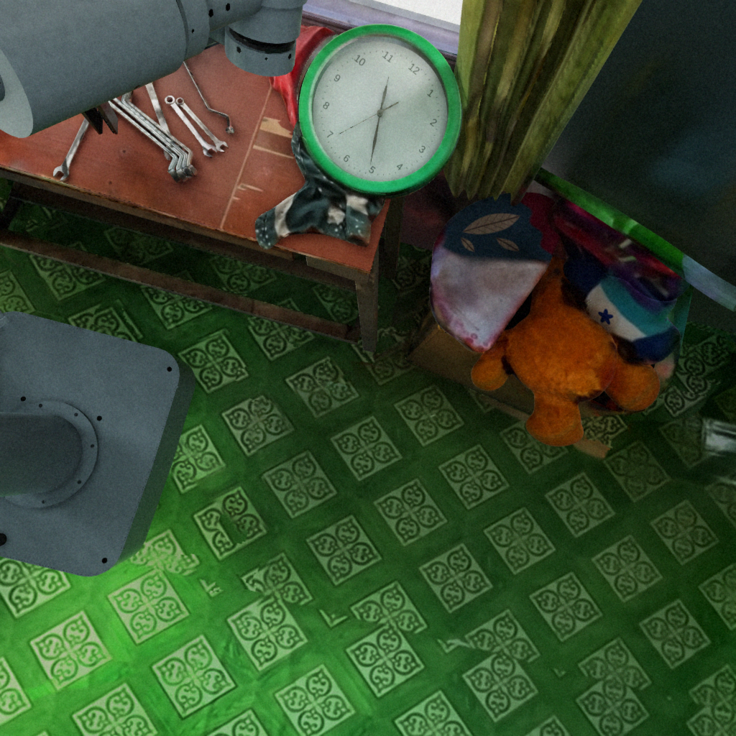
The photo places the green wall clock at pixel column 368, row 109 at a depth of 80 cm.
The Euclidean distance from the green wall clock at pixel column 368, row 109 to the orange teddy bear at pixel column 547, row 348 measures 59 cm.
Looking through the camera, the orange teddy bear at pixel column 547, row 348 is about 99 cm away.
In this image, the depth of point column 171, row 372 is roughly 116 cm.
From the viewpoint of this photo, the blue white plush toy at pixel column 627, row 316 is 99 cm away.
